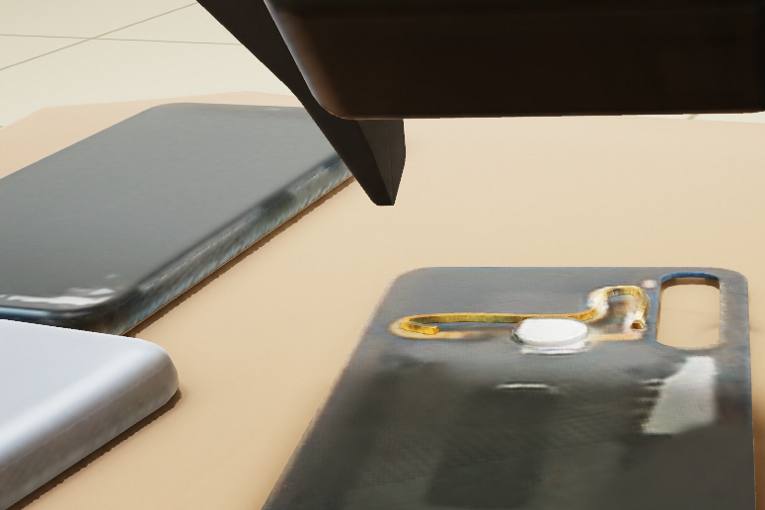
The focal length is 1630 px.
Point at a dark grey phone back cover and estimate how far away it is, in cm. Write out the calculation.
Position in the image: (492, 493)
Edge pixels: (275, 482), (755, 482)
Span in the image = 755 - 275 = 480 px
Real span ≈ 7.2 cm
Depth = focal length * real span / span in the image = 1630 * 7.2 / 480 = 24.4 cm
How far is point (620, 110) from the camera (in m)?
0.14
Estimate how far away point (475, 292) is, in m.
0.32
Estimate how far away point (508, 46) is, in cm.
12.7
